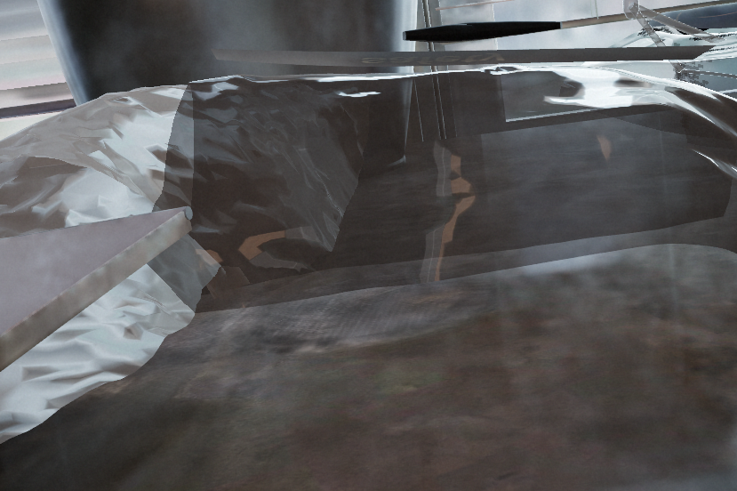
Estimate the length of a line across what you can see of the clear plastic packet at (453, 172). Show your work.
Actual span ≈ 5.1 cm
Edges: (443, 50), (462, 276)
Span in pixels = √((462 − 443)² + (276 − 50)²) = 227 px
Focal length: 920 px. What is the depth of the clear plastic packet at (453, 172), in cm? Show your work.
Distance = focal length × actual span ÷ span in pixels = 920 × 5.1 ÷ 227 = 20.7 cm
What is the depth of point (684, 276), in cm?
20.3
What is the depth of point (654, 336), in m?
0.166
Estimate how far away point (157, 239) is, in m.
0.147
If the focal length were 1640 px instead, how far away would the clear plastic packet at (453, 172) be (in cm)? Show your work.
Distance = focal length × actual span ÷ span in pixels = 1640 × 5.1 ÷ 227 = 36.8 cm
